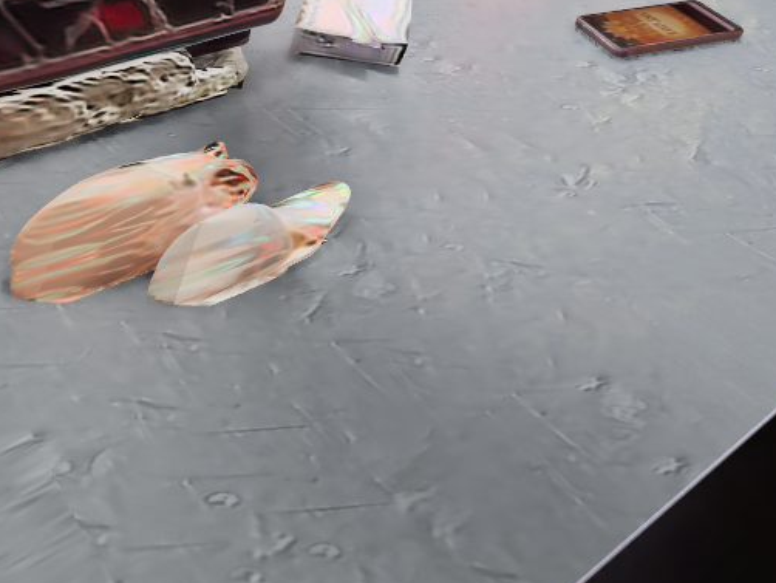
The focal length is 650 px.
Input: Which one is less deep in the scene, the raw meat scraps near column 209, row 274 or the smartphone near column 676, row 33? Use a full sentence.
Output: Comparing the raw meat scraps near column 209, row 274 and the smartphone near column 676, row 33, the smaller distance from the camera belongs to the raw meat scraps.
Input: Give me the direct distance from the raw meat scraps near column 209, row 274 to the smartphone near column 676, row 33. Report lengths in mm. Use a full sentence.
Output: The estimated distance from the smartphone near column 676, row 33 to the raw meat scraps near column 209, row 274 is 594 millimetres.
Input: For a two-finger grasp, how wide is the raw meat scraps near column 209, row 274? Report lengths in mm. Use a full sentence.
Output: To grasp the raw meat scraps near column 209, row 274, the gripper must open about 53 millimetres.
